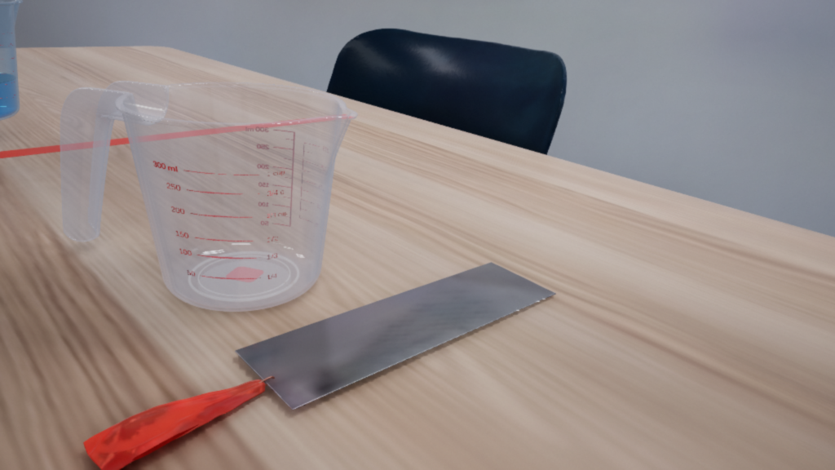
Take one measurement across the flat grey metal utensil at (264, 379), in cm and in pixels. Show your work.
True size: about 20.4 cm
Endpoints: (83, 443), (537, 284)
Apparent size = sqrt((537 - 83)^2 + (443 - 284)^2) = 481 px
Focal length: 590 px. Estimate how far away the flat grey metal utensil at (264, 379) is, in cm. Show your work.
Depth = focal length * true size / apparent size = 590 * 20.4 / 481 = 25.0 cm
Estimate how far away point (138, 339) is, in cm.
24.0
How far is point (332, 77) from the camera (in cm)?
97.2
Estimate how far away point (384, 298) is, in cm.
28.5
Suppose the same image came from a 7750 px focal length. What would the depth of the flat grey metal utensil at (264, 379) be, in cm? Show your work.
Depth = focal length * true size / apparent size = 7750 * 20.4 / 481 = 328.7 cm
